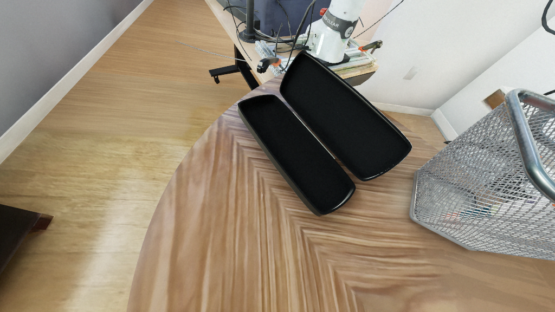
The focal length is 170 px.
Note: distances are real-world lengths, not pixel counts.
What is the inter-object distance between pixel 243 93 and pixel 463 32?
1804 mm

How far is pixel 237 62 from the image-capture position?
160.8 cm

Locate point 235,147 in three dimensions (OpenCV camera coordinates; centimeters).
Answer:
(-4.8, -1.0, 19.8)

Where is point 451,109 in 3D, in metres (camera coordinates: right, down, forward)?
(1.822, -0.486, 1.798)

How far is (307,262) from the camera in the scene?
5.96 inches

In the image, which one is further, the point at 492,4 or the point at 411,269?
the point at 492,4

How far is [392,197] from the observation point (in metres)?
0.19

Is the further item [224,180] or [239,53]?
[239,53]

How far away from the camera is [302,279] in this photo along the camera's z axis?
0.14 m

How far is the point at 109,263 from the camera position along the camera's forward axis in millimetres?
874

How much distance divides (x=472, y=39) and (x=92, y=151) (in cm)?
288.4

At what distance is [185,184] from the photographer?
0.561 ft

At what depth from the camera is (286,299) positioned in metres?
0.14

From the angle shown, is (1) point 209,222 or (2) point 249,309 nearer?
(2) point 249,309

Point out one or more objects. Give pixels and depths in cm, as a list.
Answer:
- glasses case [357,131]: 18.2 cm
- mesh pen holder [438,202]: 14.8 cm

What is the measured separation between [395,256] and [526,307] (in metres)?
0.12

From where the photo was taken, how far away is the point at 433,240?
17.4 centimetres

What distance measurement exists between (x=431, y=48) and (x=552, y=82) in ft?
2.60
